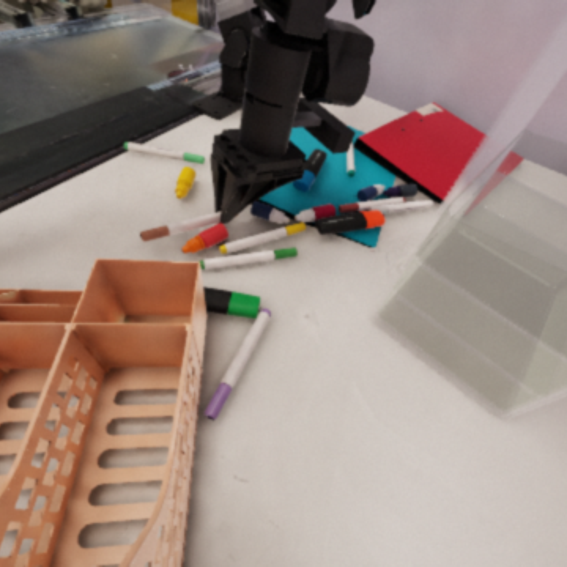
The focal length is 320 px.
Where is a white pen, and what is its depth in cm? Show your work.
Location: (251, 240)
Edges: (220, 250), (286, 231)
Apparent span = sqrt((286 - 220)**2 + (250 - 231)**2) = 69 px
Real span ~ 9.3 cm
Distance from the camera = focal length * real span / apparent span = 320 * 9.3 / 69 = 43.1 cm
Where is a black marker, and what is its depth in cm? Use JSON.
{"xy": [355, 224], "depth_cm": 44.9}
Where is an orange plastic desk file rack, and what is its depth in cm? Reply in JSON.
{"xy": [128, 312], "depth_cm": 32.9}
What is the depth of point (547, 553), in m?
0.26
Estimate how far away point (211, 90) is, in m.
0.69
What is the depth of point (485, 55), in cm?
67.1
